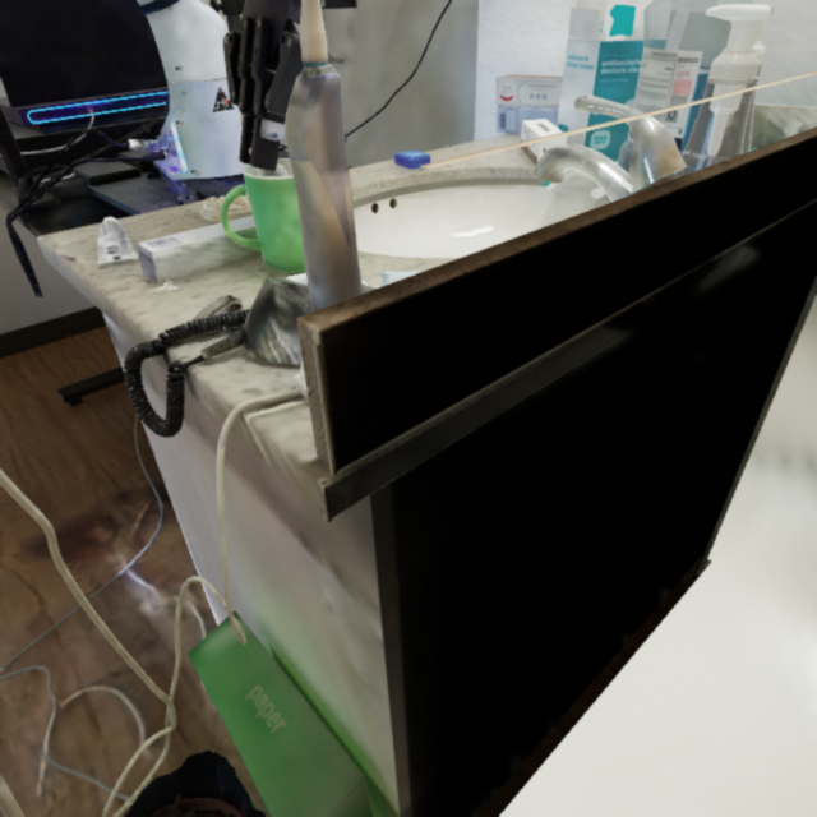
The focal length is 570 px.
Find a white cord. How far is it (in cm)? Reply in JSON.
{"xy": [84, 601], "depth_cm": 30.7}
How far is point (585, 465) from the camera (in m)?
0.54
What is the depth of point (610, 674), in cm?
108.4
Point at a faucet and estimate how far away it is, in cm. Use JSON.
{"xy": [654, 160], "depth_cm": 50.6}
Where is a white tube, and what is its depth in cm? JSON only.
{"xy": [121, 249], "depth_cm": 57.4}
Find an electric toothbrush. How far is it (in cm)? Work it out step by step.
Position in the image: (313, 184)
Endpoints: (296, 190), (350, 185)
Size in the image = √((350 - 296)² + (190 - 185)²) = 54 px
Physical size ≈ 2.9 cm
Distance from the camera = focal length · physical size / size in the image = 570 · 2.9 / 54 = 30.6 cm
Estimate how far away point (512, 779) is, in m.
0.94
